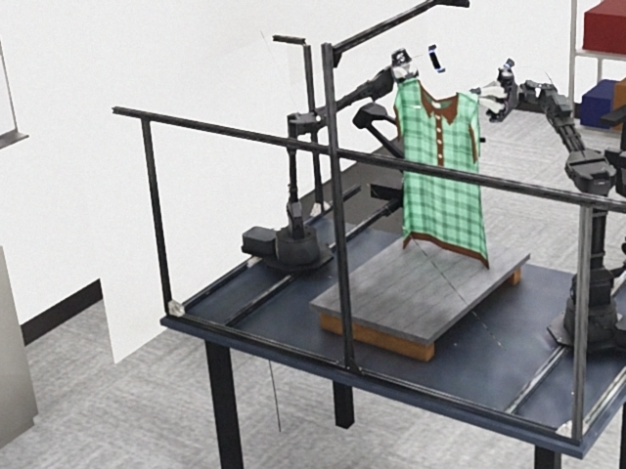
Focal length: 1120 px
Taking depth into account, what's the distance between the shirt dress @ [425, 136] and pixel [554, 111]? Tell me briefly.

Looks like 1.2 ft.

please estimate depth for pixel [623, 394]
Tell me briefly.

The depth is 8.8 ft.

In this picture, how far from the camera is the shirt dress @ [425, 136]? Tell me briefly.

Close to 10.0 ft.

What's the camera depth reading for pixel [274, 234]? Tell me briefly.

Around 11.2 ft.

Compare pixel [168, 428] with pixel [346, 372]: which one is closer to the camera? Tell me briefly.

It's pixel [346, 372].

